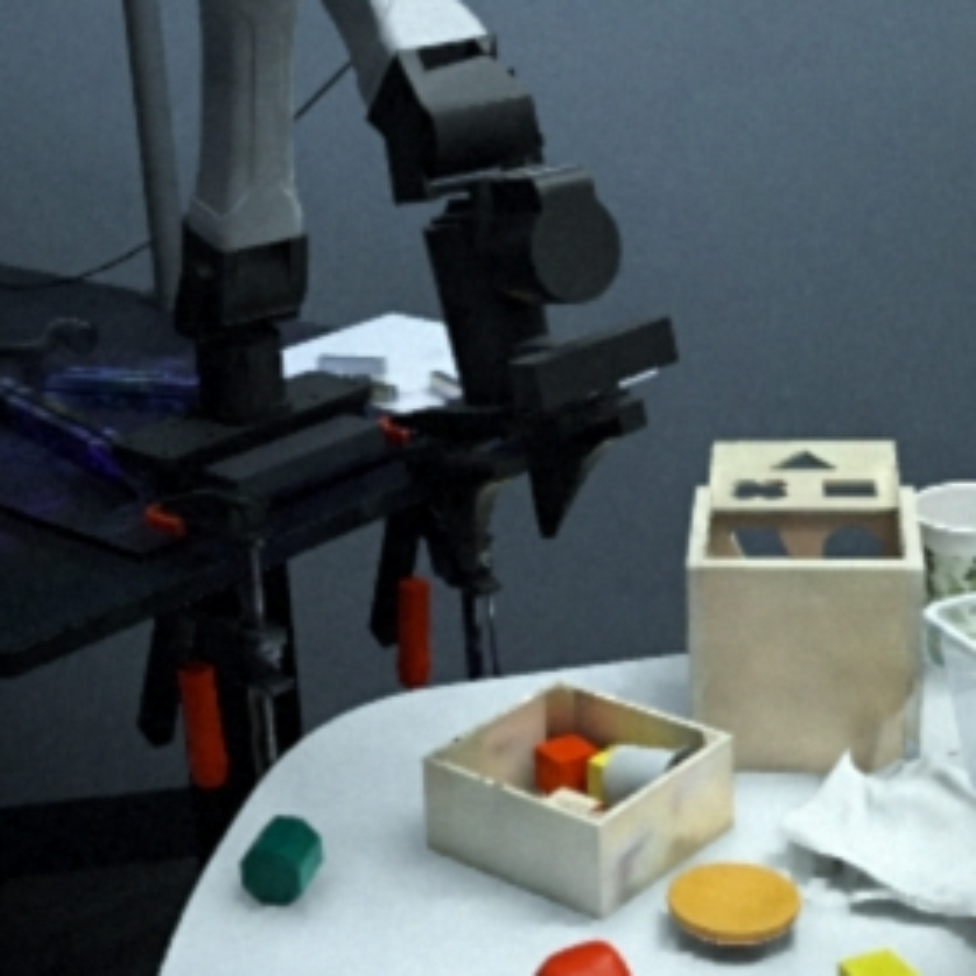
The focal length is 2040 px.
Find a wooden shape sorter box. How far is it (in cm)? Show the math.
Position in the image: (764, 655)
Endpoints: (686, 608), (923, 608)
Size in pixels = 923 − 686 = 237 px
True size ≈ 13.9 cm
Distance from the camera = focal length × true size ÷ size in pixels = 2040 × 13.9 ÷ 237 = 119.6 cm
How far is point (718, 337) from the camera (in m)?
2.44
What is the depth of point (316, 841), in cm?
119.9
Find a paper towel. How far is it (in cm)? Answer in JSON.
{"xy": [855, 830], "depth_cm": 117.1}
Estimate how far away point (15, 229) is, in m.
2.35
